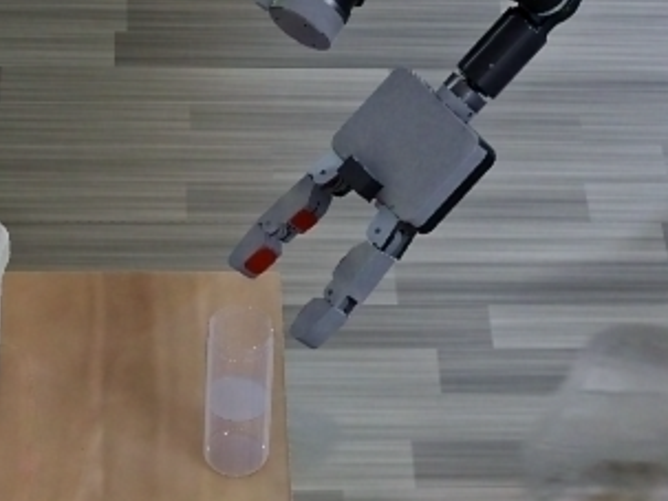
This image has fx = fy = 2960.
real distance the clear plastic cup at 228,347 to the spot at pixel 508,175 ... 169 cm.
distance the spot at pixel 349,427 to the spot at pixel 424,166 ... 130 cm.
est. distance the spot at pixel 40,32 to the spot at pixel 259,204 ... 54 cm.
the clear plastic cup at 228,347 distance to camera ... 297 cm.
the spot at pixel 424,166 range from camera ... 293 cm.
